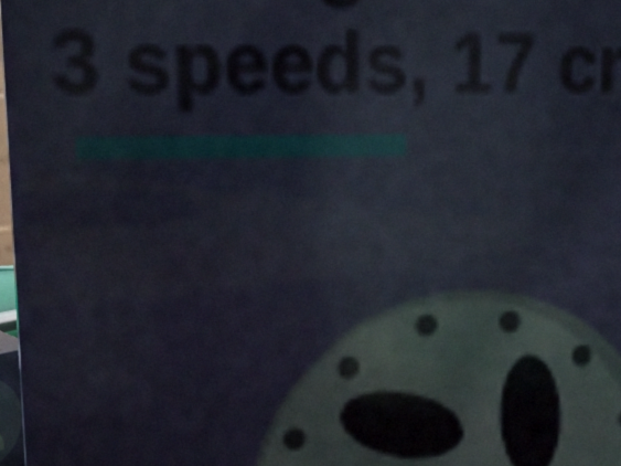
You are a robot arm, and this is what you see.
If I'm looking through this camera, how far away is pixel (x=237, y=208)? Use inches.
The camera is separated from pixel (x=237, y=208) by 2.8 in.

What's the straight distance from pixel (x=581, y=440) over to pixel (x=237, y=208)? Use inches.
The distance of pixel (x=581, y=440) from pixel (x=237, y=208) is about 1.8 in.

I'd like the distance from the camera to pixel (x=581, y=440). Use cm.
The camera is separated from pixel (x=581, y=440) by 7.9 cm.

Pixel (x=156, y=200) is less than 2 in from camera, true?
No.

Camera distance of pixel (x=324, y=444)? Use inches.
The camera sees pixel (x=324, y=444) at a depth of 3.0 in.

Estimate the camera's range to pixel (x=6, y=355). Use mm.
The estimated depth of pixel (x=6, y=355) from the camera is 353 mm.

